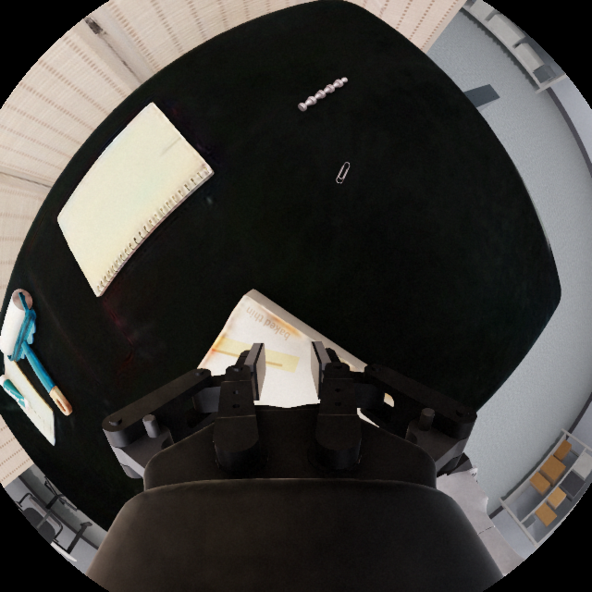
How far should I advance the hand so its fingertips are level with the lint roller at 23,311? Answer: 7.2 cm.
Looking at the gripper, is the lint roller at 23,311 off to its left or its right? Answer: Left.
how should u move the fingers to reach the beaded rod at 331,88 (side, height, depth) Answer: Right 5.0 cm, up 26.9 cm and forward 9.5 cm.
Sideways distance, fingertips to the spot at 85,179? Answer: Left 27.3 cm.
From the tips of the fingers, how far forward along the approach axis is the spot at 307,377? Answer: 5.1 cm.
